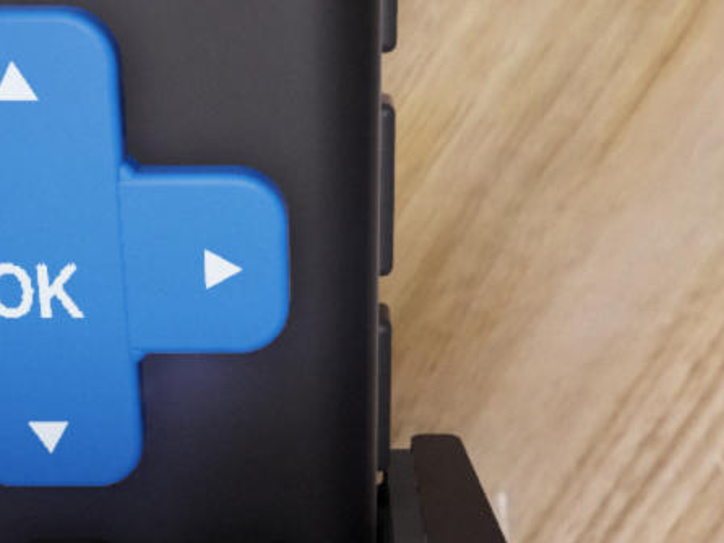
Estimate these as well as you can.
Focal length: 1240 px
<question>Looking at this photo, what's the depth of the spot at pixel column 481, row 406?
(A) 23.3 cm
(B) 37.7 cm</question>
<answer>A</answer>
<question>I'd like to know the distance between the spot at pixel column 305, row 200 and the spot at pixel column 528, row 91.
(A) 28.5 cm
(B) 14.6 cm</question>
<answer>B</answer>
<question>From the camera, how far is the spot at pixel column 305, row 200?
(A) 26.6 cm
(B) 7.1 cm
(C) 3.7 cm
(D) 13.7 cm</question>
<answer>B</answer>
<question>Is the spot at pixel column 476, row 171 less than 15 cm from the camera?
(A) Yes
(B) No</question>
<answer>B</answer>
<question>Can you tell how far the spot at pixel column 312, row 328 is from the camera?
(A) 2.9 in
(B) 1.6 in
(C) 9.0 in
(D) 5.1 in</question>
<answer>A</answer>
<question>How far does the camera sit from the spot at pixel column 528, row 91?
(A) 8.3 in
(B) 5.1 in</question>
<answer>A</answer>
